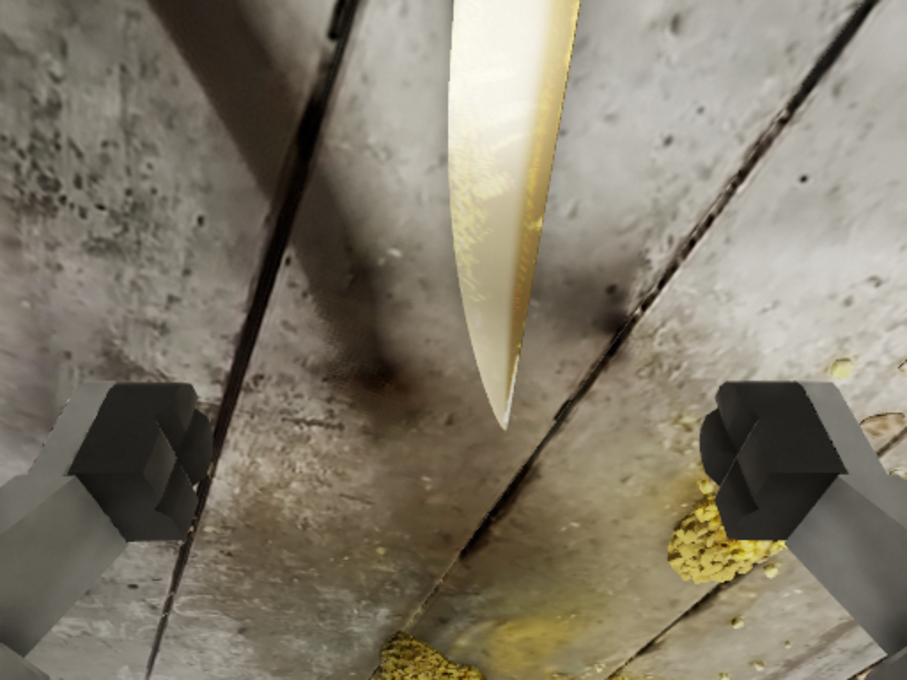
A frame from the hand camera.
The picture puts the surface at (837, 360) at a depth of 16.2cm.
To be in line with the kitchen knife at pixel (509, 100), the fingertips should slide 1.0cm to the right.
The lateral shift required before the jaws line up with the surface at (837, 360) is 9.9cm to the right.
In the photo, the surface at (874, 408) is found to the right of the gripper.
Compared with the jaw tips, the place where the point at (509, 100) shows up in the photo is higher.
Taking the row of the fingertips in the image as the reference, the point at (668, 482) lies below it.
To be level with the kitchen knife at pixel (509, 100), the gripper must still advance 5.5cm.
